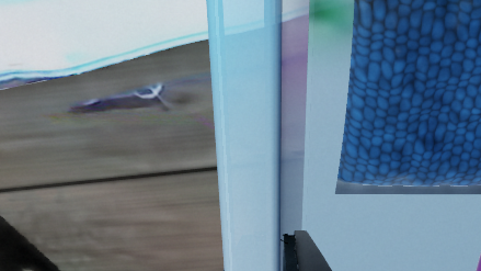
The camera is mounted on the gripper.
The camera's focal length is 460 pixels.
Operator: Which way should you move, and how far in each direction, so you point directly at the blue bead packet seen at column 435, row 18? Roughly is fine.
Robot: 3 centimeters to the right, 5 centimeters up
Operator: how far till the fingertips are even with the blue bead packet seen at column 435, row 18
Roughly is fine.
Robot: approximately 2 centimeters
